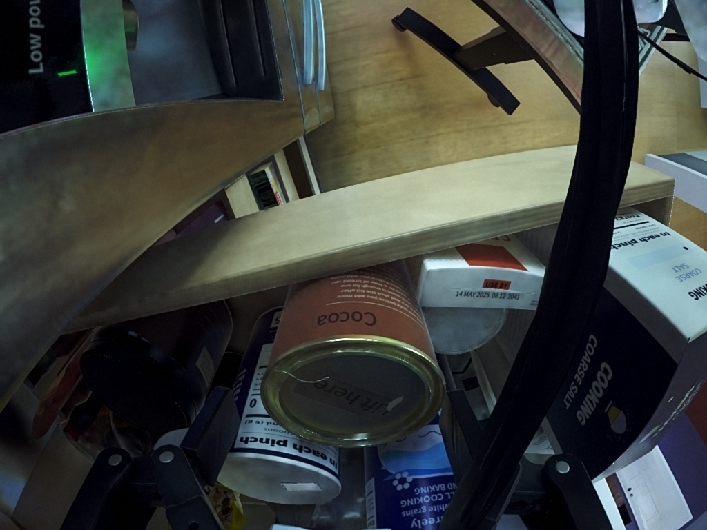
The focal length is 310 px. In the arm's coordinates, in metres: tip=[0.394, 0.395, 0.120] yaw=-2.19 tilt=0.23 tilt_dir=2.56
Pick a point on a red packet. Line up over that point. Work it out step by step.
Red packet: at (68, 385)
Where the gripper would land: (343, 263)
Error right in the image ≈ -0.225 m
Error up in the image ≈ -0.052 m
Image right, in the arm's axes = (cos(yaw), sin(yaw)) = (cos(-2.19), sin(-2.19)) = (-0.580, -0.814)
Image up, in the arm's axes = (-sin(yaw), cos(yaw)) = (0.814, -0.580)
Move = error right × image right + error up × image up = -0.225 × (-0.580, -0.814) + (-0.052) × (0.814, -0.580) = (0.088, 0.213) m
New position = tip + move = (0.394, 0.395) + (0.088, 0.213) = (0.482, 0.608) m
Length of the move = √(0.088² + 0.213²) = 0.230 m
Lined up to begin with (within 0.02 m)? 0.230 ≥ 0.02, so no
